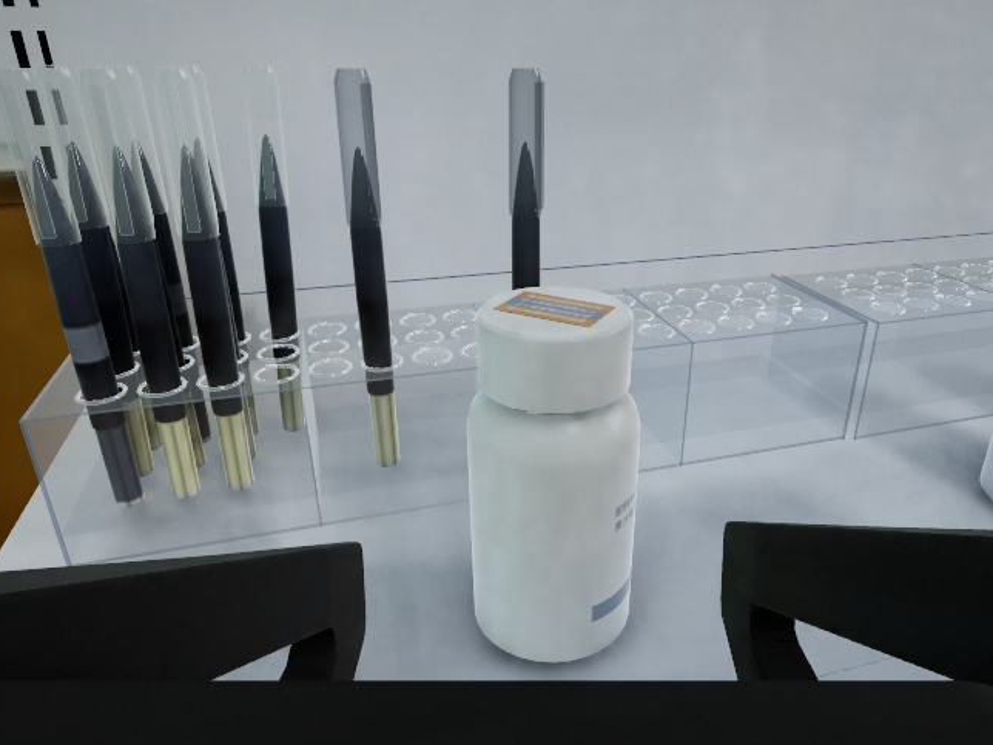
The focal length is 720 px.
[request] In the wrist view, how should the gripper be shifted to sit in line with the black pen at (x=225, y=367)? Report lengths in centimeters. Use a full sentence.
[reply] To line the gripper up with the black pen at (x=225, y=367), it should move 10.3 centimeters to the left and 0.8 centimeters up.
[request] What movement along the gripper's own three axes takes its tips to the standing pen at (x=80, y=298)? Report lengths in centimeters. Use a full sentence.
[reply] The displacement from the fingertips to the standing pen at (x=80, y=298) in the end-effector frame is 13.7 centimeters to the left, 3.1 centimeters up and 11.4 centimeters forward.
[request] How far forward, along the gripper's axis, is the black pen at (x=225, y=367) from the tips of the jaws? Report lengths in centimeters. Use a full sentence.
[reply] Only counting the approach direction, the black pen at (x=225, y=367) is forward of the fingertip plane by 12.9 centimeters.
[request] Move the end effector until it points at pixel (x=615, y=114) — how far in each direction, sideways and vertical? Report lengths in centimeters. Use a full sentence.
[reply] The planar move that aligns the end effector with pixel (x=615, y=114) is 3.8 centimeters to the right and 11.5 centimeters up.
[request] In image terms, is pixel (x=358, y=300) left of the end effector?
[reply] Yep.
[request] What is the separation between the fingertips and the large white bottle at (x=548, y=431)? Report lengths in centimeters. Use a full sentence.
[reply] From the fingertips, the distance to the large white bottle at (x=548, y=431) comes to 6.5 centimeters.
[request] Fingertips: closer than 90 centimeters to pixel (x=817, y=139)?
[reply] Yep.
